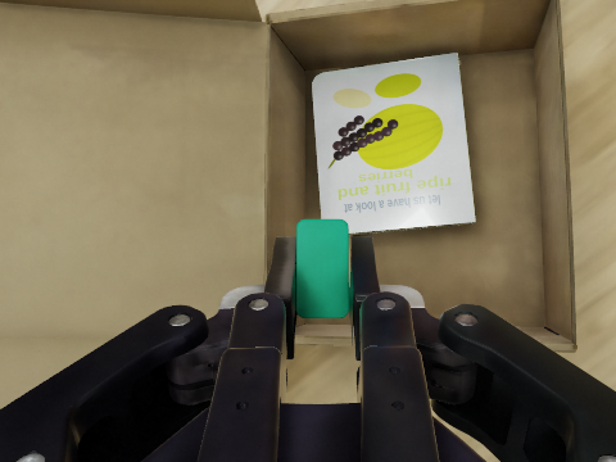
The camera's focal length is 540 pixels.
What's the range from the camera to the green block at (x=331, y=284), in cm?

~15.5 cm

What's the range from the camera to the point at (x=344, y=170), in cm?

~32.4 cm

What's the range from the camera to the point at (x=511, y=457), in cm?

~11.5 cm

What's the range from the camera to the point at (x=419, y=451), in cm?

~8.5 cm

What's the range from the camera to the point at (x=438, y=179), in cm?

~31.0 cm

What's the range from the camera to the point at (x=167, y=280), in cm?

~27.1 cm

